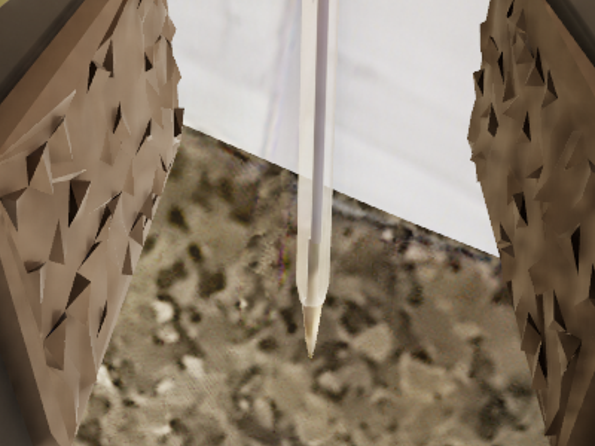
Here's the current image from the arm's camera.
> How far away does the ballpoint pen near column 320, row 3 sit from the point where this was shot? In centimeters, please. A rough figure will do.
15 cm
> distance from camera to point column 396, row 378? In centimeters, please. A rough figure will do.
20 cm
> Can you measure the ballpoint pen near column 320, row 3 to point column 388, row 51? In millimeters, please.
20 mm
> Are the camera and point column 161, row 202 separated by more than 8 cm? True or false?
true
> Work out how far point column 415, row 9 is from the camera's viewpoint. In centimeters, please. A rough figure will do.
16 cm
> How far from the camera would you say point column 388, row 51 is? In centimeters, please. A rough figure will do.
16 cm
